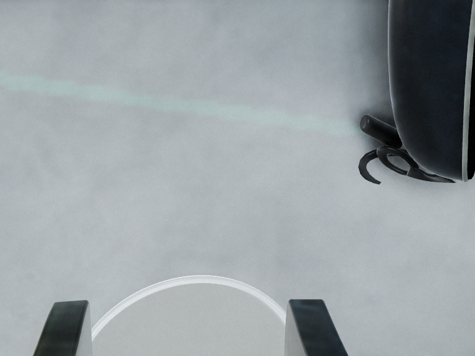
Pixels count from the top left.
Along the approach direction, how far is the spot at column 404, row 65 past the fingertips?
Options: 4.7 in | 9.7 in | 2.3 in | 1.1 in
4.7 in
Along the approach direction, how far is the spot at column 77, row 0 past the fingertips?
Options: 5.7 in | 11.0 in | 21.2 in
5.7 in
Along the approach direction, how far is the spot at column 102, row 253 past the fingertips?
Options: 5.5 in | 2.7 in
5.5 in
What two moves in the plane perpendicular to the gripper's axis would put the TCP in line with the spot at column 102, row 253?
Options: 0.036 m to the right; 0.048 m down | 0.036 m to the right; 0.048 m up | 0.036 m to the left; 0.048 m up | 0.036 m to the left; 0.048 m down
0.036 m to the left; 0.048 m down
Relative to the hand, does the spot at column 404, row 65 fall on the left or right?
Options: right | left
right
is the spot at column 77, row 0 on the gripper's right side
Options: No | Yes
No
